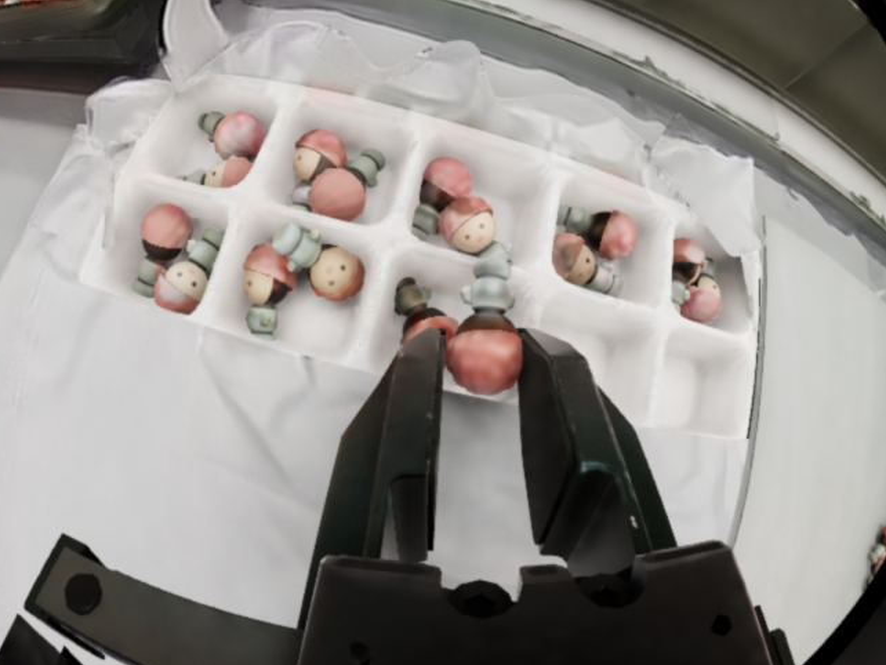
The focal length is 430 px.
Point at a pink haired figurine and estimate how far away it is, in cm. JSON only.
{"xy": [494, 366], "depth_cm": 9.4}
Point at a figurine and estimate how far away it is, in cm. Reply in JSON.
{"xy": [244, 130], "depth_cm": 13.1}
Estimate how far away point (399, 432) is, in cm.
6.1
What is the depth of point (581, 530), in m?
0.061
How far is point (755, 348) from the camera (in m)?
0.135
